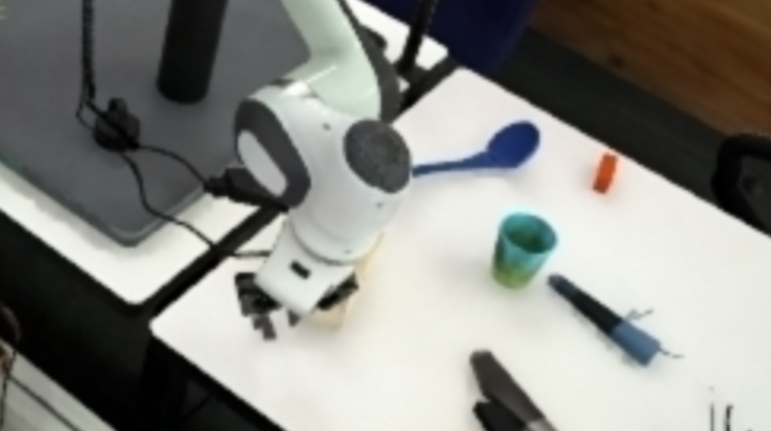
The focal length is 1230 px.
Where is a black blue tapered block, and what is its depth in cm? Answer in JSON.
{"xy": [613, 328], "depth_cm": 150.6}
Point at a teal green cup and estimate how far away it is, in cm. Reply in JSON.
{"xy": [528, 245], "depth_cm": 156.9}
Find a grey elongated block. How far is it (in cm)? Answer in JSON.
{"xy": [521, 413], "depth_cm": 137.8}
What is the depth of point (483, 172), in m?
1.722
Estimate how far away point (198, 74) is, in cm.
166.3
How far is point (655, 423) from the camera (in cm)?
142.5
